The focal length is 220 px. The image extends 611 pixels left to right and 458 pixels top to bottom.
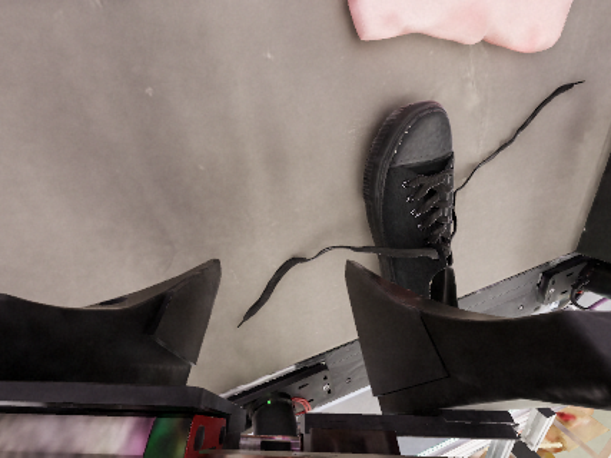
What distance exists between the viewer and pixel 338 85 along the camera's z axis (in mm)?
213

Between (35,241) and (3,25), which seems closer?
(3,25)

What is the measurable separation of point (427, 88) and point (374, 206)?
134 mm

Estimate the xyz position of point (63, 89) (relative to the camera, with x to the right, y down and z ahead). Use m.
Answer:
(-0.186, -0.107, 0.145)

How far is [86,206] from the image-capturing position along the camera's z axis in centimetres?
17.4

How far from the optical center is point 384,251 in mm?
233

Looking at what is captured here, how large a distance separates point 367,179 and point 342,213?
0.047 m

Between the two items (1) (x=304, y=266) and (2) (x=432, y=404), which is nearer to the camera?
(2) (x=432, y=404)

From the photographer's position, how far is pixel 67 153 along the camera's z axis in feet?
0.518

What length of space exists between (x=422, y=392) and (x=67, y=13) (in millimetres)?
296

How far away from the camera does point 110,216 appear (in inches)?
7.21

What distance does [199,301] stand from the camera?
0.356 ft

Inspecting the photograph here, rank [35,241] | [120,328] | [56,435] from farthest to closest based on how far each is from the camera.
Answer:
[35,241] > [120,328] > [56,435]

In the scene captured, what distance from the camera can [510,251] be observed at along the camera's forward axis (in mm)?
393

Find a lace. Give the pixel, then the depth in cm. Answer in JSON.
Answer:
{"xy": [255, 307], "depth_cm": 26.7}

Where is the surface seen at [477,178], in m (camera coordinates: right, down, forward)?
(0.221, -0.067, 0.313)

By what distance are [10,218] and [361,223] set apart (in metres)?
0.343

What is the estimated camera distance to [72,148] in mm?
158
